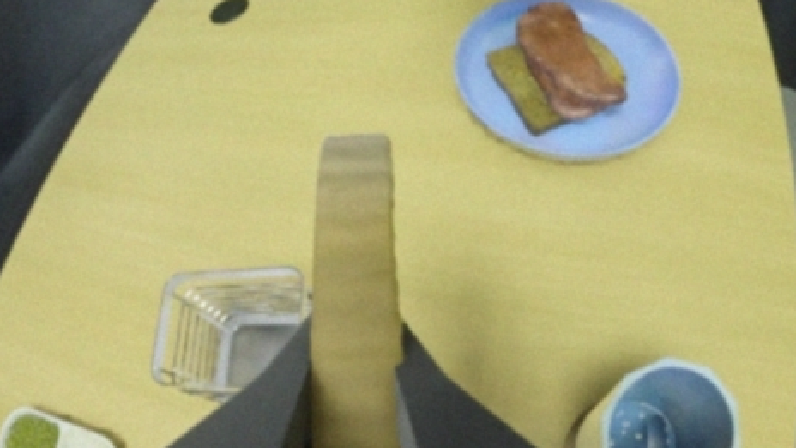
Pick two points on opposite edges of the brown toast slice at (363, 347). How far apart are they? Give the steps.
Actual size ≈ 1.4 cm
Edge pixels: (310, 348), (401, 347)
Size in pixels = √((401 − 310)² + (348 − 347)²) = 91 px
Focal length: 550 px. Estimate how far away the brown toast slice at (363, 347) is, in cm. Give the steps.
Depth = focal length × actual size ÷ size in pixels = 550 × 1.4 ÷ 91 = 8.5 cm
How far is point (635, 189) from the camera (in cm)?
41.9
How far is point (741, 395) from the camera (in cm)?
32.8
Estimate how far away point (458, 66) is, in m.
0.476
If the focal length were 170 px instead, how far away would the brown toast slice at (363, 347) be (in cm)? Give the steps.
Depth = focal length × actual size ÷ size in pixels = 170 × 1.4 ÷ 91 = 2.6 cm
